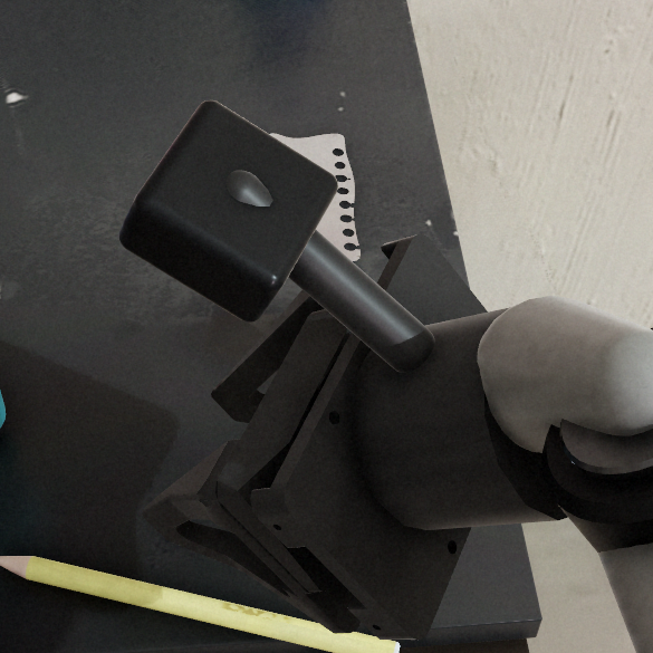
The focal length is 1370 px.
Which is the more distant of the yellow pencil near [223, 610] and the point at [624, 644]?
the point at [624, 644]

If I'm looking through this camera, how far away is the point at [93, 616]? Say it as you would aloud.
fifty-one centimetres

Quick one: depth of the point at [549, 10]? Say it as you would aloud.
ninety-eight centimetres

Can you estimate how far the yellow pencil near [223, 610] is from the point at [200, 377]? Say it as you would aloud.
eleven centimetres

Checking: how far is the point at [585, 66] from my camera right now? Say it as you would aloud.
one hundred two centimetres

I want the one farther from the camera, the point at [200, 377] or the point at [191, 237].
the point at [200, 377]

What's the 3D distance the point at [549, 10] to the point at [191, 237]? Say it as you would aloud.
seventy-one centimetres

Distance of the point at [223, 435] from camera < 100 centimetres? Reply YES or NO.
YES

